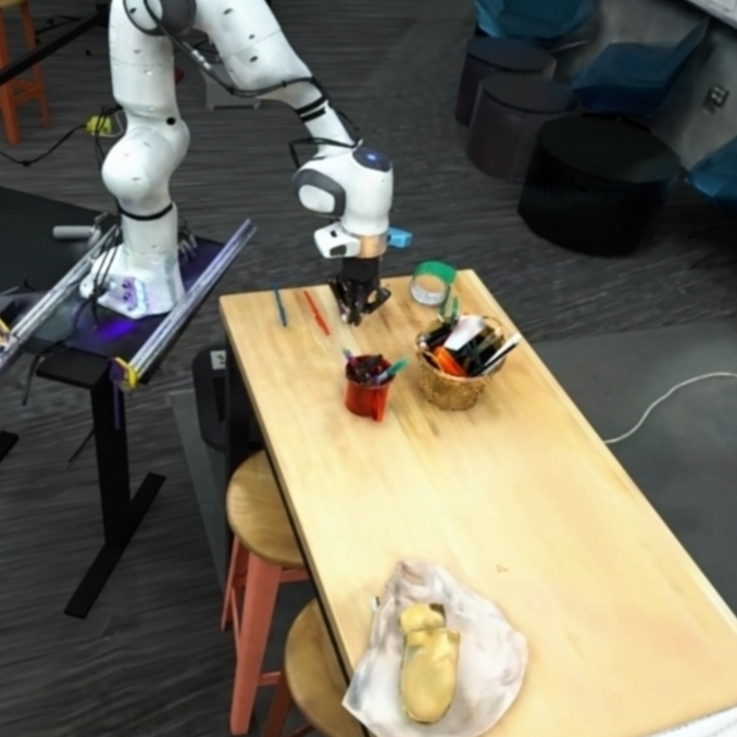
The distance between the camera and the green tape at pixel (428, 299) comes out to 1.79 m.
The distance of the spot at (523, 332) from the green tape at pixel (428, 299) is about 1.74 m.
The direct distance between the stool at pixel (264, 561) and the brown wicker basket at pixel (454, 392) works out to 0.53 m.
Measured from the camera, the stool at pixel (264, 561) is 1.64 m away.
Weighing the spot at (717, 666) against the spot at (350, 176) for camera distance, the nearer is the spot at (717, 666).
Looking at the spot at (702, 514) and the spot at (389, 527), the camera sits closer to the spot at (389, 527).
